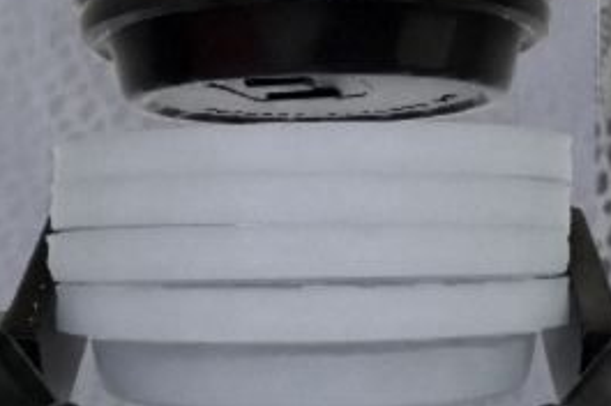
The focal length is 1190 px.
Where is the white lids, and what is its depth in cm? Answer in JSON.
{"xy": [330, 294], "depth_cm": 15.1}
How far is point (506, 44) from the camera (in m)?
0.192
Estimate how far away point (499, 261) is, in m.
0.160
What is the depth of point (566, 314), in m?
0.174
